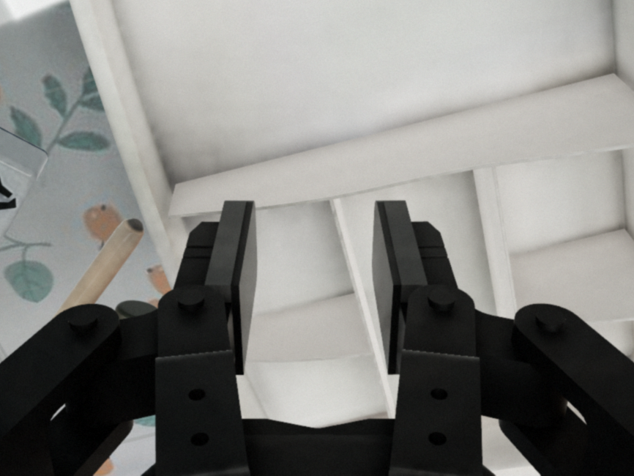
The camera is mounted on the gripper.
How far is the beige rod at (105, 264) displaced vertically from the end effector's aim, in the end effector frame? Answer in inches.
3.3 in down
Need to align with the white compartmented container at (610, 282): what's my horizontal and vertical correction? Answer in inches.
3.8 in right, 1.9 in down
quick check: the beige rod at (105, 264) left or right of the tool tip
Left
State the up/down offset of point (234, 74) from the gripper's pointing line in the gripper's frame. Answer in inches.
0.5 in up
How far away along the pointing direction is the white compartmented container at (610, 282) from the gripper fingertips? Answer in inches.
2.3 in
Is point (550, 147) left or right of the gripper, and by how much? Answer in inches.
2.6 in right
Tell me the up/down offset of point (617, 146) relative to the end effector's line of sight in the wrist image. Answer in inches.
0.3 in up
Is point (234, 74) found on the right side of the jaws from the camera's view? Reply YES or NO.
NO
